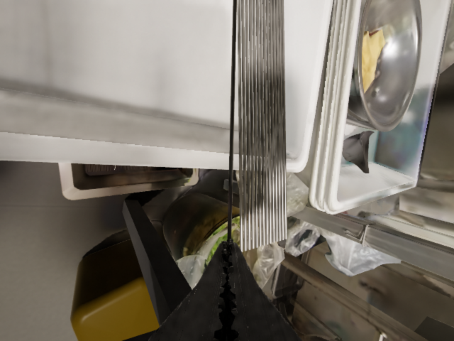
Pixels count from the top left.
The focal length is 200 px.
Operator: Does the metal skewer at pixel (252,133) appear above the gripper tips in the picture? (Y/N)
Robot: Y.
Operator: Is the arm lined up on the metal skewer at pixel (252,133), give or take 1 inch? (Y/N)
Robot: N
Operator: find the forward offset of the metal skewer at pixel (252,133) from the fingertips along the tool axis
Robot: Approx. 0.072 metres.
